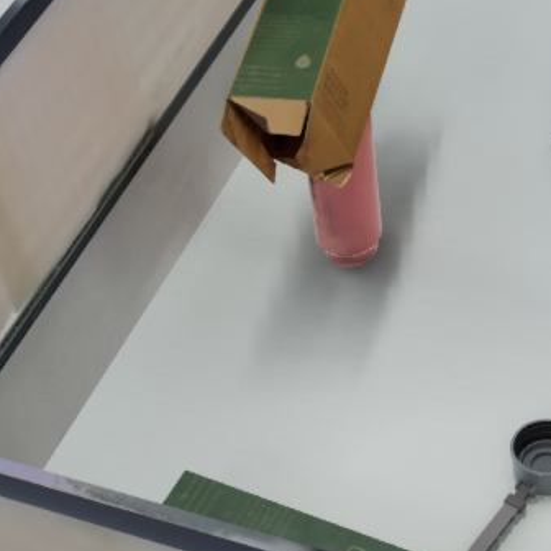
Order the point at [218, 499] and the point at [336, 233] by distance to the camera: which is closest?
1: the point at [336, 233]
2: the point at [218, 499]
2: the point at [218, 499]
Checking: how far is the grey lid near [546, 445] from my camera right now?
1: 2.564 m
2: 1.209 m
3: 0.570 m
2: 1.209 m
What's the length of the vector from the grey lid near [546, 445] to the point at [304, 530]?
1: 0.496 m
2: 0.217 m
3: 0.328 m
4: 0.750 m
2: 0.217 m
How far from the camera would you say the point at [304, 530] is?
1: 2.278 m
2: 1.116 m
2: 1.116 m
Say the depth of the point at [333, 0].
1: 1.237 m
2: 0.741 m
1: 1.237 m
From where this photo was taken, how far away is the point at [274, 58]?
1: 0.720 m
2: 0.433 m
3: 1.197 m
3: 1.197 m
